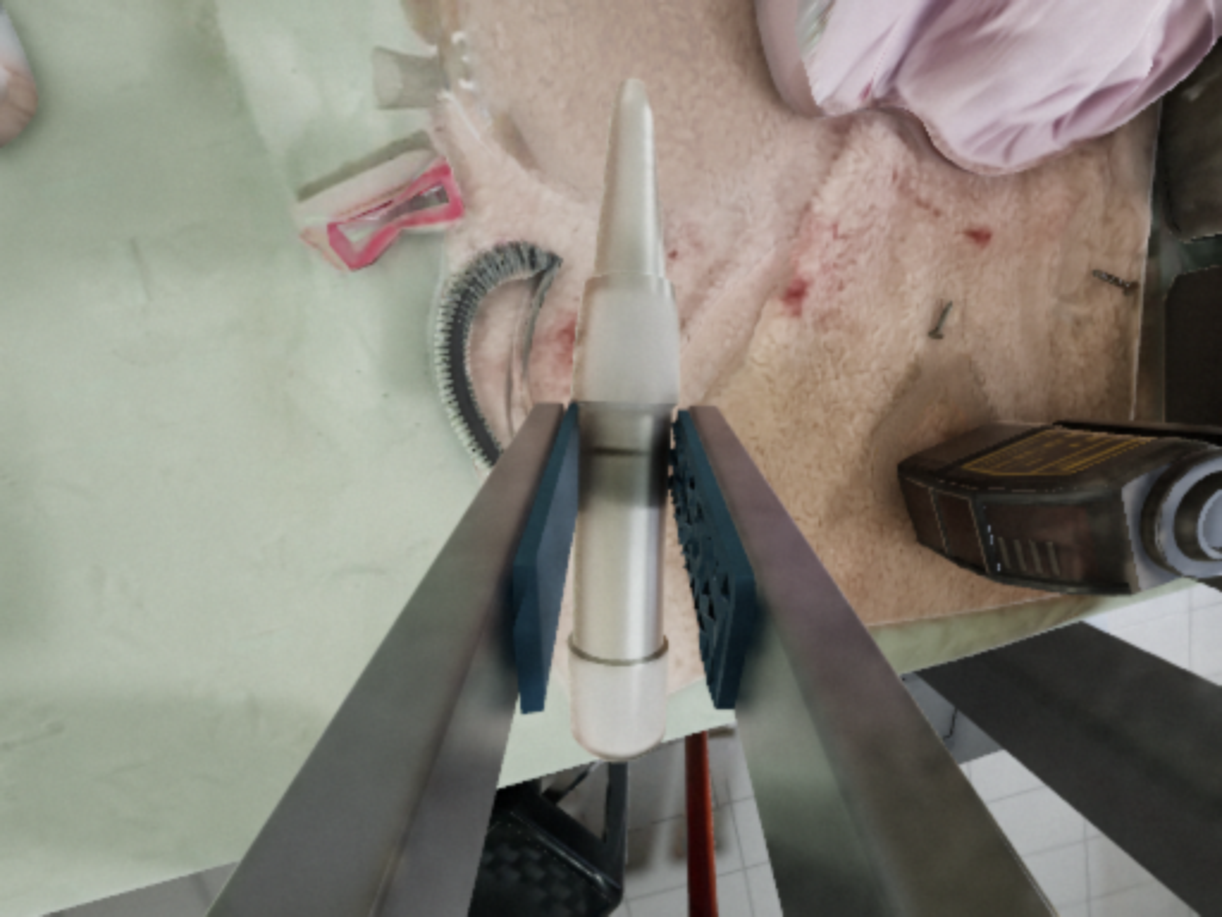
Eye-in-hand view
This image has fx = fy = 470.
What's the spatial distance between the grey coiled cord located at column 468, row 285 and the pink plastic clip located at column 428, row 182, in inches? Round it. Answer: about 2 in
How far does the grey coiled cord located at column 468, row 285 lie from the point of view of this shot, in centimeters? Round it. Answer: about 22 cm
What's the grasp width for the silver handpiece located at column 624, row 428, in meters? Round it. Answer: about 0.02 m
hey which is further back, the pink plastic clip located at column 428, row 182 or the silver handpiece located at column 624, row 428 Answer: the pink plastic clip
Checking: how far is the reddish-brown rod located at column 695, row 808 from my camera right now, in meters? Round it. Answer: about 0.80 m
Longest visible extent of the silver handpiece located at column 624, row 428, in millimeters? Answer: about 127 mm
